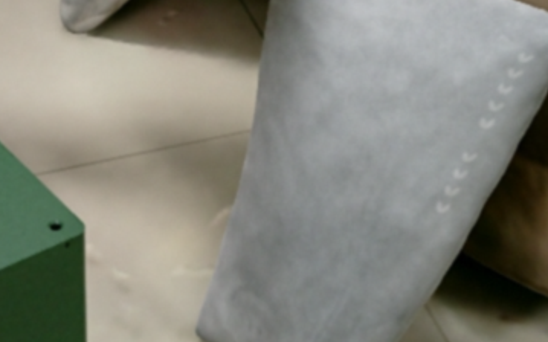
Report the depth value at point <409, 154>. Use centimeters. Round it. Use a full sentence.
Point <409, 154> sits 234 centimeters from the camera.
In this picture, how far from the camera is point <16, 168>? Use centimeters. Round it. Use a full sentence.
Measured from the camera, point <16, 168> is 236 centimeters away.
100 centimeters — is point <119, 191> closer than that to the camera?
no
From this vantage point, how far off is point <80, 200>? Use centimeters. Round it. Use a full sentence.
In this image, the depth of point <80, 200> is roughly 271 centimeters.
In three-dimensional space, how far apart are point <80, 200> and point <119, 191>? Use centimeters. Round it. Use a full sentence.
As the crow flies, point <80, 200> to point <119, 191> is 4 centimeters.
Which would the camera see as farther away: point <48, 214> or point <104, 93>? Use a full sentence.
From the camera's viewpoint, the farther of point <48, 214> and point <104, 93> is point <104, 93>.
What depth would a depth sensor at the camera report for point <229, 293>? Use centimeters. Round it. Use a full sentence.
The picture puts point <229, 293> at a depth of 249 centimeters.
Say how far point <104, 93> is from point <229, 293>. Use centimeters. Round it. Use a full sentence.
A string stretched from point <104, 93> to point <229, 293> would measure 42 centimeters.
